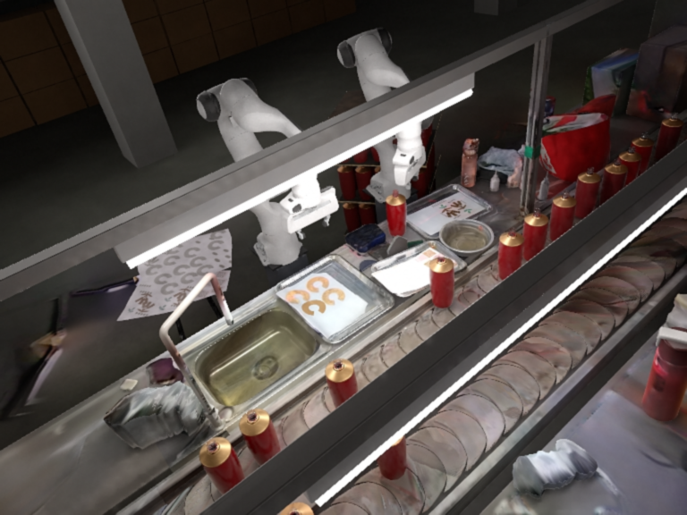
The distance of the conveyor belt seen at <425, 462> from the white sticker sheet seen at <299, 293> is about 0.80 m.
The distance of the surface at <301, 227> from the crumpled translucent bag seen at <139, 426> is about 0.75 m.
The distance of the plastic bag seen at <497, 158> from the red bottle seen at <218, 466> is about 1.79 m.
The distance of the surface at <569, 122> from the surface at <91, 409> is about 2.25 m.
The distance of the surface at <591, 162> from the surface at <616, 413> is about 1.27 m.
